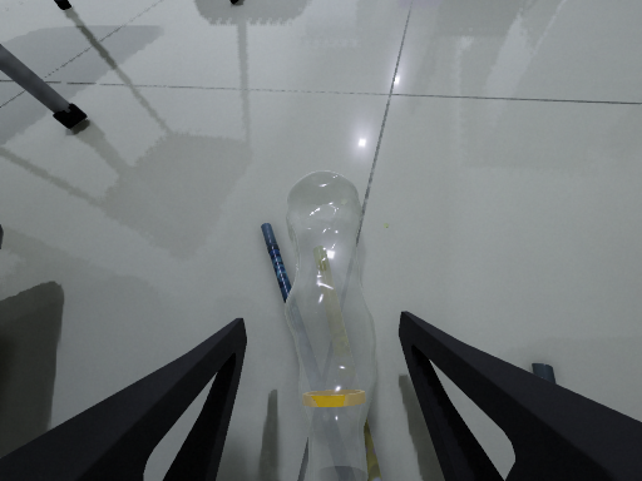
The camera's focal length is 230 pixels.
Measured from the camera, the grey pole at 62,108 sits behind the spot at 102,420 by ten inches.
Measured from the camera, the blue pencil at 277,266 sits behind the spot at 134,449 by five inches.
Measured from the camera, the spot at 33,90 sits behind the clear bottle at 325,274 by six inches.
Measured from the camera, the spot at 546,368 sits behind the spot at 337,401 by one inch.
